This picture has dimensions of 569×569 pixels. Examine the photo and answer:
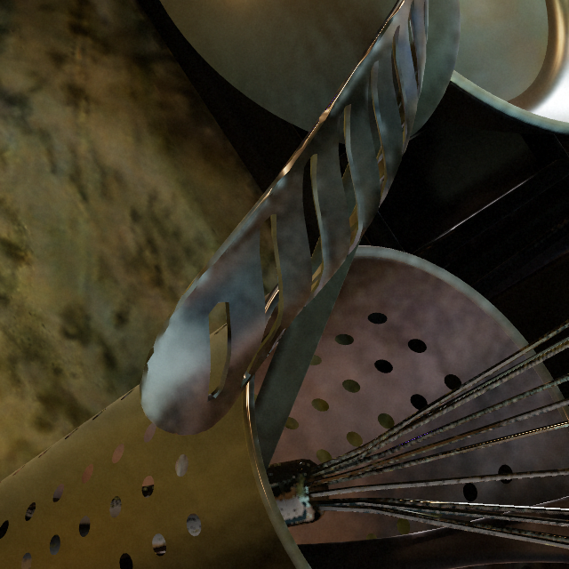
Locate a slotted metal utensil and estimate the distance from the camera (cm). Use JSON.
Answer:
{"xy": [181, 388], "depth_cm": 35.1}

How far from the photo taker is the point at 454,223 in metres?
0.82

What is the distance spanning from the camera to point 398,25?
34.8 cm

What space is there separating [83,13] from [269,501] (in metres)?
0.35

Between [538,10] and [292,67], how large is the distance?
0.48m

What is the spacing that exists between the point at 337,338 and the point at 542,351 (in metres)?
0.25

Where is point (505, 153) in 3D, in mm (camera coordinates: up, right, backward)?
(66, 111, -880)

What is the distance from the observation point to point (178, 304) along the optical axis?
0.33 m

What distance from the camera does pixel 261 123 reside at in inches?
28.69

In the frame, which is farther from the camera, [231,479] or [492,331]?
[492,331]

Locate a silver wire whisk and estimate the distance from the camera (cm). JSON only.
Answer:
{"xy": [299, 507], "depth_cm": 48.5}

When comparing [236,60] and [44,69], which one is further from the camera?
[44,69]

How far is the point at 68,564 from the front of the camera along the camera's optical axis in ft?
1.53

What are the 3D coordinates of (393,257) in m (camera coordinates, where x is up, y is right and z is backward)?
(0.007, 0.029, -0.471)

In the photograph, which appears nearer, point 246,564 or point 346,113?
point 346,113

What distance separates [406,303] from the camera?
0.49 m

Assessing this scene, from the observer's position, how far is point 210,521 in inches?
16.60

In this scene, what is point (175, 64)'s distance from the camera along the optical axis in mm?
724

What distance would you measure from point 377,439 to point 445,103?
0.29 metres
